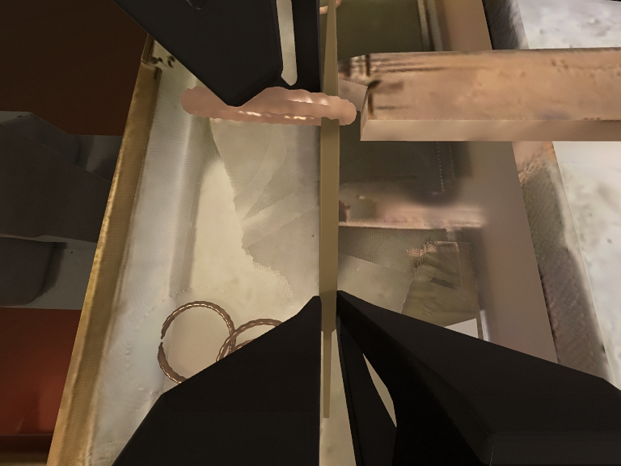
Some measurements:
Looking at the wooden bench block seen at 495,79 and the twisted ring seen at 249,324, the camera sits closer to the wooden bench block.
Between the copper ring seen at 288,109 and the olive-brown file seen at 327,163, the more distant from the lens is the olive-brown file.
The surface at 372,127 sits 78 millimetres from the camera.
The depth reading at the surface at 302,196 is 181 millimetres.
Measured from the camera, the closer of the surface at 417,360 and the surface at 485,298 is the surface at 417,360.
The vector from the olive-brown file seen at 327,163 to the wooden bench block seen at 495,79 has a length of 66 millimetres.
